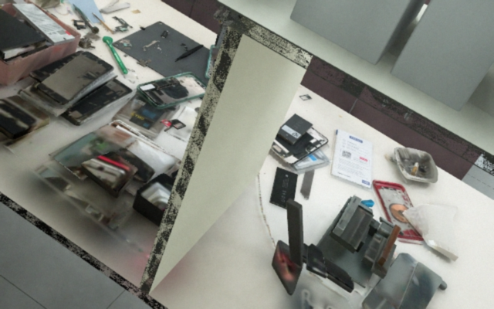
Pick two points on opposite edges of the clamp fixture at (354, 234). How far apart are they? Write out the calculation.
Actual span ≈ 11.6 cm
Edge pixels: (333, 220), (391, 260)
Span in the image = √((391 − 333)² + (260 − 220)²) = 70 px
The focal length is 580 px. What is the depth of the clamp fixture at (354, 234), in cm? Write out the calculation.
Distance = focal length × actual span / span in the image = 580 × 11.6 / 70 = 96.1 cm
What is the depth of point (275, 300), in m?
0.86
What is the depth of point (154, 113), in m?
1.10
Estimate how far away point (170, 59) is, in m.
1.26
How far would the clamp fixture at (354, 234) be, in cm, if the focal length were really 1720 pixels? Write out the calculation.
Distance = focal length × actual span / span in the image = 1720 × 11.6 / 70 = 285.0 cm
